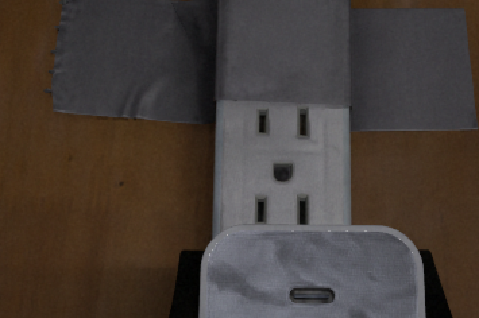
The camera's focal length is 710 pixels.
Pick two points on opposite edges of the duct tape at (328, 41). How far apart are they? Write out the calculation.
True span ~ 14.9 cm
Edges: (58, 36), (469, 56)
Apparent span = sqrt((469 - 58)**2 + (56 - 36)**2) = 411 px
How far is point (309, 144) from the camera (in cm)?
22.1
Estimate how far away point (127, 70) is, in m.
0.255
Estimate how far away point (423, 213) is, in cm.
24.4
